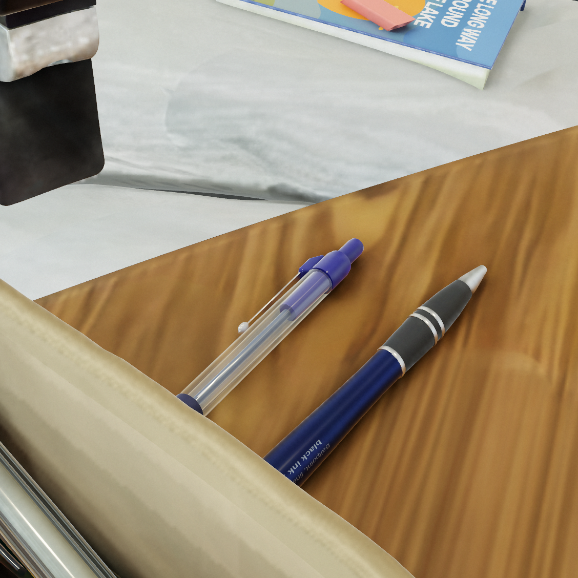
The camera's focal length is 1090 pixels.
Could you estimate how far the eraser at x=388, y=14 is from the camera (millimetres)? Digits only. Answer: 876
What's the spatial distance between the ballpoint pen at x=356, y=391 and the eraser at x=388, y=14 (millimetres)? Digits only. Answer: 632
Tell me the distance from the camera to the ballpoint pen at x=356, y=391. Answer in millimetres. Digits only. Answer: 298
Depth of the point at x=305, y=146 from the viewer (millimetres)? Digits only. Answer: 851
distance from camera to the point at x=569, y=165 (millimetres)? Digits only. Answer: 391
The point at x=449, y=369 and the point at x=306, y=490: distance (millimetres)? Digits only. Answer: 60
What distance separates the point at x=116, y=144 from the camera (millimetres)? Digits only. Answer: 846
